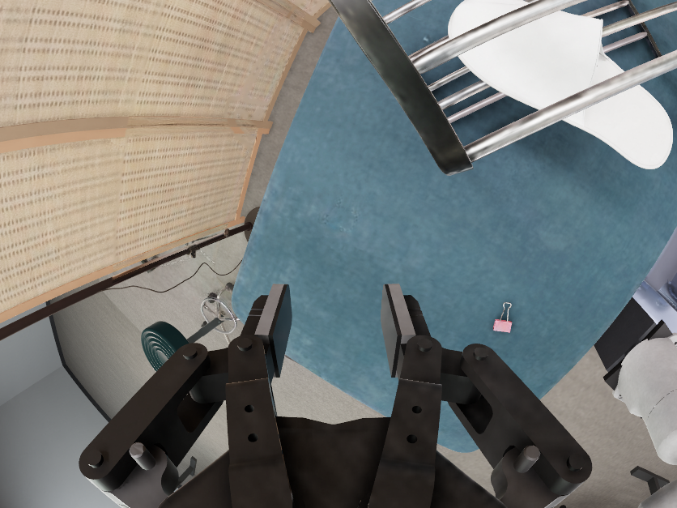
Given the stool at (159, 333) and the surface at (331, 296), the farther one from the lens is the stool at (159, 333).
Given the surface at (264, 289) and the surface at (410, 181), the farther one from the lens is the surface at (264, 289).
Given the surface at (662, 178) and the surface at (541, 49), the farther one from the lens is the surface at (662, 178).
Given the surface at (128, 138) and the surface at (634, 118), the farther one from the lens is the surface at (128, 138).
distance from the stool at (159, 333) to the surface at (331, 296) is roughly 1057 mm
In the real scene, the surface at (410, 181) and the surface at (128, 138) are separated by 771 mm, point to point.
